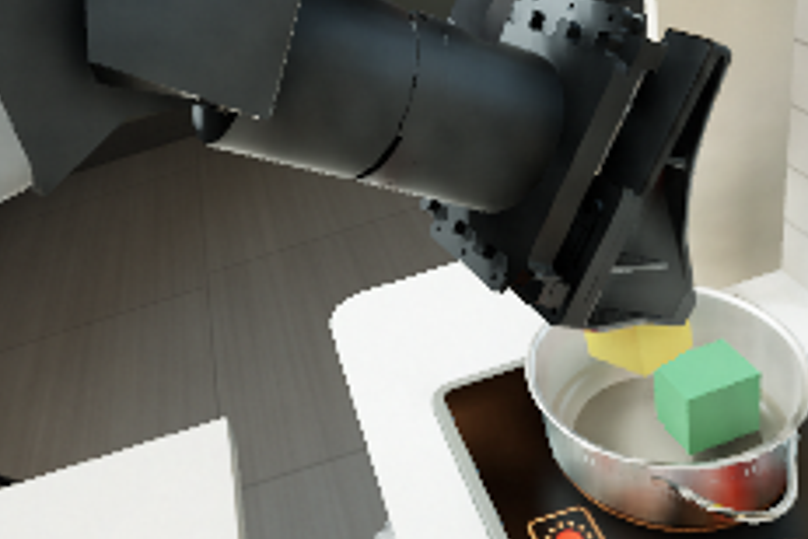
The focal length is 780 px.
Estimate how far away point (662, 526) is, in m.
0.355
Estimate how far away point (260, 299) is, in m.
1.558
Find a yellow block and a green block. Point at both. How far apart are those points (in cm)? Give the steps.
Yellow block: at (610, 348), depth ≈ 32.1 cm
Green block: at (715, 386), depth ≈ 36.4 cm
Offset in the image plane ≈ 7.1 cm
Depth offset = 36.4 - 32.1 = 4.3 cm
Straight-line distance = sqrt(offset in the image plane^2 + depth offset^2) = sqrt(7.1^2 + 4.3^2) = 8.3 cm
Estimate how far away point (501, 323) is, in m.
0.502
